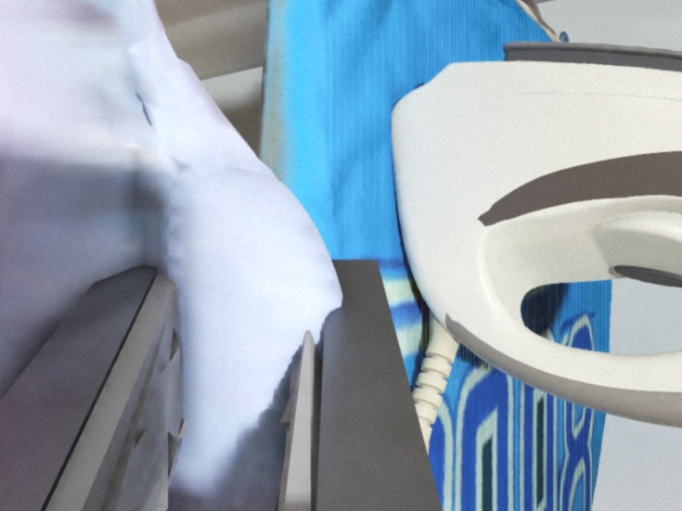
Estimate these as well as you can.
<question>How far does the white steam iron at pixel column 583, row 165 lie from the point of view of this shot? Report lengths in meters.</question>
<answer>Depth: 0.301 meters.</answer>
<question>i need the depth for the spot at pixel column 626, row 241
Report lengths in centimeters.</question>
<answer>Roughly 31.9 centimeters from the viewpoint.</answer>
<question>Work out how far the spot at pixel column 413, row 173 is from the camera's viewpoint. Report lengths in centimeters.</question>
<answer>It's about 34.2 centimeters away.</answer>
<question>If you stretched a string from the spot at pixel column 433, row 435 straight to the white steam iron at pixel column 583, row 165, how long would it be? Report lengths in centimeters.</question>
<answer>Looks like 15.2 centimeters.</answer>
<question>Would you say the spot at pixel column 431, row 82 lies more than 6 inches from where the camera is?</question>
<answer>Yes.</answer>
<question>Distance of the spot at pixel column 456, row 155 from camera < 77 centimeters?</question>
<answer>Yes.</answer>
